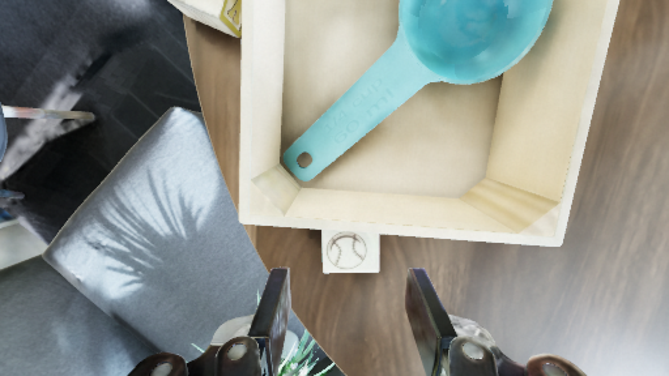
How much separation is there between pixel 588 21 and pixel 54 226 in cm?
182.8

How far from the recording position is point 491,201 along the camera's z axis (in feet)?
0.472

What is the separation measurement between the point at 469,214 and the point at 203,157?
0.834 meters

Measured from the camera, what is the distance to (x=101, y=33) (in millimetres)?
1133

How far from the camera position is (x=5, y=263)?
113.7 centimetres

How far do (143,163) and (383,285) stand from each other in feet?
2.861

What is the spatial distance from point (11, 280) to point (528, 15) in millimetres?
1239

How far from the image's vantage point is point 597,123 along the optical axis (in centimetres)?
16.5

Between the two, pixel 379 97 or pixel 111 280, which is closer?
pixel 379 97

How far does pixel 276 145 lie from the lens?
0.507 feet

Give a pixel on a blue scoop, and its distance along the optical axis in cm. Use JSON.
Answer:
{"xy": [442, 34], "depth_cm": 15.1}

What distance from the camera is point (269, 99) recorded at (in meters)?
0.132

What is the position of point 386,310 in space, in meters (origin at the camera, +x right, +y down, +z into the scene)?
(0.035, 0.082, 0.190)

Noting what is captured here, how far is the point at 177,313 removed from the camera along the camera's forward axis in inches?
35.17

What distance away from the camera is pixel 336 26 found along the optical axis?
15.3 centimetres

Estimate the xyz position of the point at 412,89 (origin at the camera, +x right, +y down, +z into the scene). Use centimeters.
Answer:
(3.6, -4.5, 13.1)

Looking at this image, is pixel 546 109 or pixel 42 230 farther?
pixel 42 230

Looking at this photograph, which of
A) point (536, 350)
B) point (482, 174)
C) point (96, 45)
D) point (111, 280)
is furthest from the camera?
point (96, 45)
